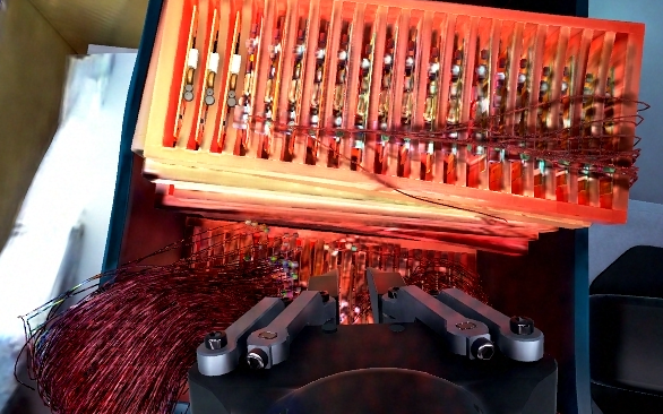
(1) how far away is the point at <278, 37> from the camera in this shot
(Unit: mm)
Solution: It's about 348 millimetres away.
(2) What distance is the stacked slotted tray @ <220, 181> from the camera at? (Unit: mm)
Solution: It's roughly 386 millimetres from the lens.
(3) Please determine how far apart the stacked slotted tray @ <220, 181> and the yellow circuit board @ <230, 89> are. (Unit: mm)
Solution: The distance is about 78 millimetres.
